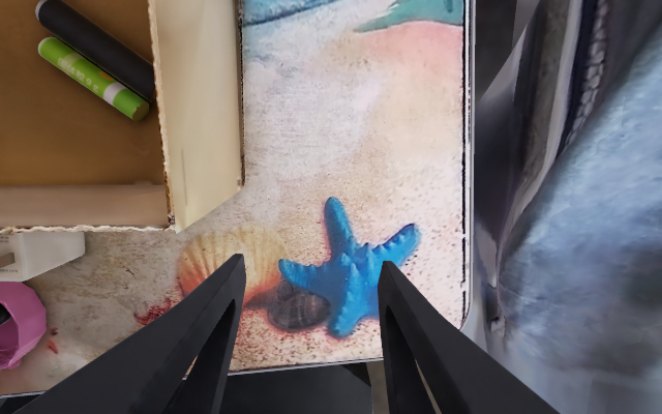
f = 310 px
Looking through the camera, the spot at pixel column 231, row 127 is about 20.1 cm away.
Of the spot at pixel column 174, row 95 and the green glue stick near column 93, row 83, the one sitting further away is the green glue stick near column 93, row 83.
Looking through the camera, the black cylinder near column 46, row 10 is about 18.1 cm away.
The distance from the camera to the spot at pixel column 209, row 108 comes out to 16.1 cm.
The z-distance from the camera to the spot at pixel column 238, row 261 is 10.0 cm.
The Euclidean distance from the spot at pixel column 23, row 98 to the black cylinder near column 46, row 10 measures 6.4 cm.
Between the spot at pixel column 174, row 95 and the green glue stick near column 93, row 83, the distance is 11.9 cm.
